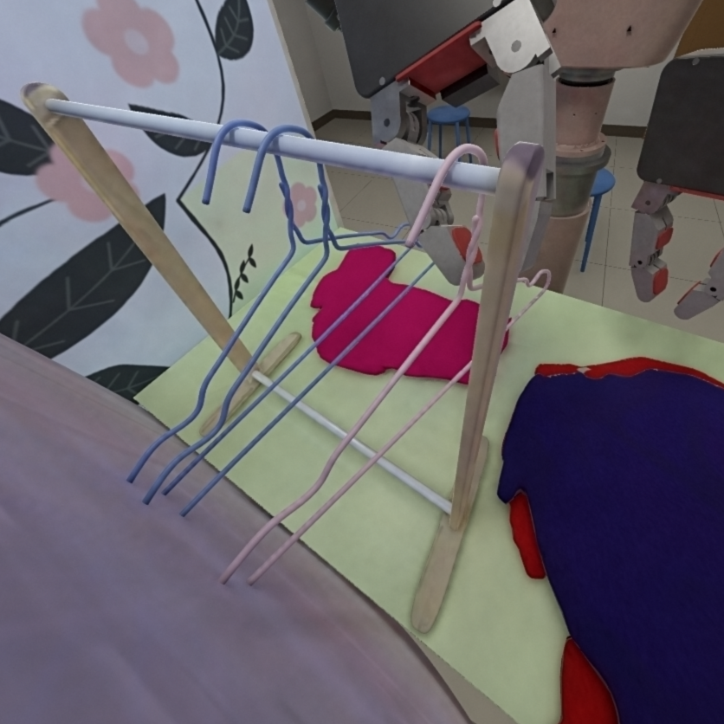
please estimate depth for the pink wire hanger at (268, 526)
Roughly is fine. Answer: Roughly 20 centimetres.
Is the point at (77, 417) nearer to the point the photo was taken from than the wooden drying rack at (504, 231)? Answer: No.
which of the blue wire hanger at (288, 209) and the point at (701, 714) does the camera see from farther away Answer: The point at (701, 714).
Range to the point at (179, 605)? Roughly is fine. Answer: Roughly 15 centimetres.
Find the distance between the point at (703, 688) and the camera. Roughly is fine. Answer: Roughly 31 centimetres.
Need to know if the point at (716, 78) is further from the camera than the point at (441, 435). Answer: No.
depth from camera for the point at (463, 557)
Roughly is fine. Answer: Roughly 45 centimetres.
